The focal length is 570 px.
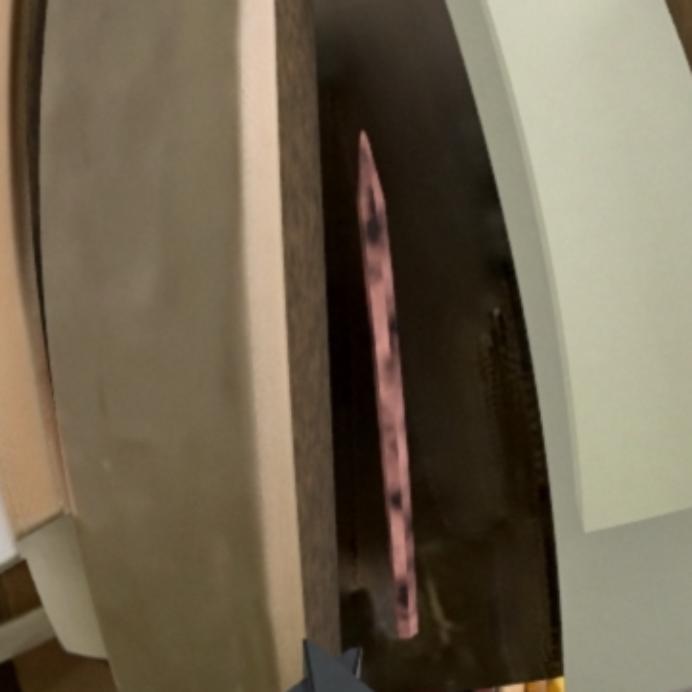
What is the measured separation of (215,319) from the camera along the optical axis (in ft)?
0.354

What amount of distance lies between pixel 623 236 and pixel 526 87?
0.037m

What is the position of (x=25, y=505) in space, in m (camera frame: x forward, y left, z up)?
(0.118, 0.076, -0.041)

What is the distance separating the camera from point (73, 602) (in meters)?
0.177

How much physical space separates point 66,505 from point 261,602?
5.7cm

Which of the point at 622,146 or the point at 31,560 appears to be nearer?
the point at 622,146

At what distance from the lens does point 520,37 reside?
0.103m

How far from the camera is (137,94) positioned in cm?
10.4

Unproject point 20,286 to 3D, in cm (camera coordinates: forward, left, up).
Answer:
(12.0, 7.8, 1.2)

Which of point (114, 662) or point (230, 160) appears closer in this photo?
point (230, 160)

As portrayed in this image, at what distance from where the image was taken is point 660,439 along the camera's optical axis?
0.111 metres

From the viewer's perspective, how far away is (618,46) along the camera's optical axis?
0.098 m

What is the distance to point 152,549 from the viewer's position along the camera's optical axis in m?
0.123

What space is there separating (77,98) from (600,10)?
0.118 metres

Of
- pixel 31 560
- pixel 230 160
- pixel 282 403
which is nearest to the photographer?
pixel 230 160

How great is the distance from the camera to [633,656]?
5.44 inches

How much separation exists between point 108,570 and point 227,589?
34 mm
